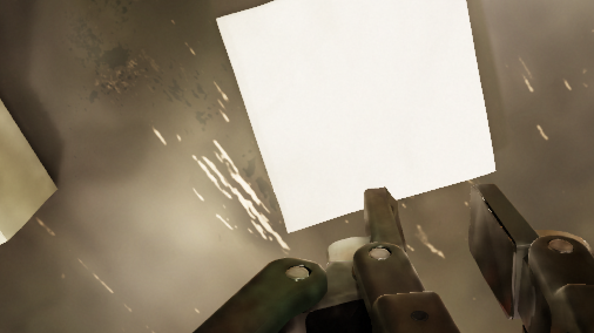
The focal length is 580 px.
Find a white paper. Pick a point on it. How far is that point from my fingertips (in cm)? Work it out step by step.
Where the fingertips would meet: at (428, 214), depth ≈ 17.3 cm
White paper: at (417, 110), depth ≈ 41.9 cm
Forward = object depth - fingertip depth = 41.9 - 17.3 = 24.6 cm
Right of the fingertips ≈ 4.5 cm
Down from the fingertips ≈ -5.7 cm
Distance = sqrt(forward^2 + right^2 + down^2) = sqrt(24.6^2 + 4.5^2 + (-5.7)^2) = 25.6 cm
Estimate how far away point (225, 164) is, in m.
0.426
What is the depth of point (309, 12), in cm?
39.1
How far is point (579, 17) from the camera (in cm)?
40.5
